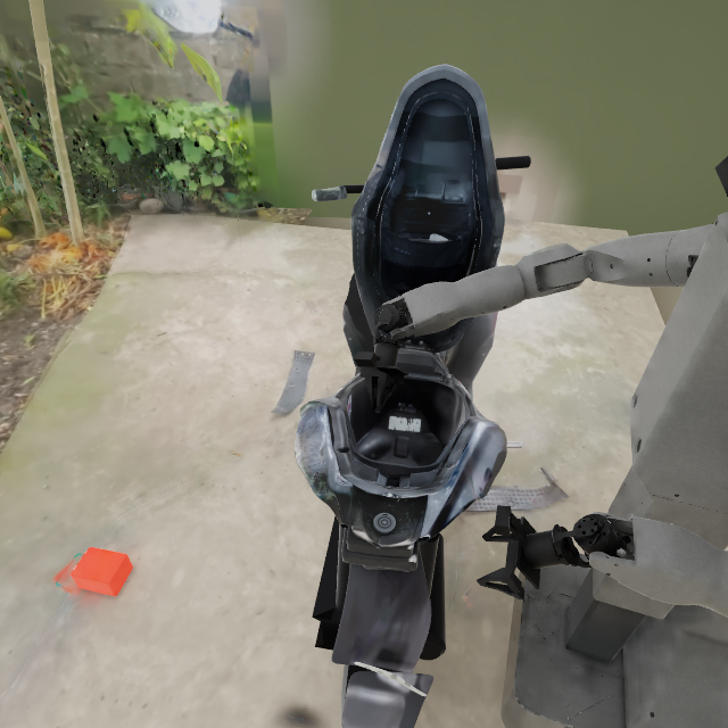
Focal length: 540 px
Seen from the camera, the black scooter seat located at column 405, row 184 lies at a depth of 1.47 m.
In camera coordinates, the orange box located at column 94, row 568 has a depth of 1.82 m.
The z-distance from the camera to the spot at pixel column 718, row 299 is 0.76 m.
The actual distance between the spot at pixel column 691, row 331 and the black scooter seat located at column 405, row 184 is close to 0.86 m.
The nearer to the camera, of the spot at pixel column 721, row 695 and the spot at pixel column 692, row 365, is the spot at pixel column 692, row 365.
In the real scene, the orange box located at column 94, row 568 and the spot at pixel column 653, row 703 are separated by 1.67 m, point to point.
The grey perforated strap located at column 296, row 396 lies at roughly 2.58 m from the camera.
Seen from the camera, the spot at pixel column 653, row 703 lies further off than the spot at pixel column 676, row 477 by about 0.31 m.
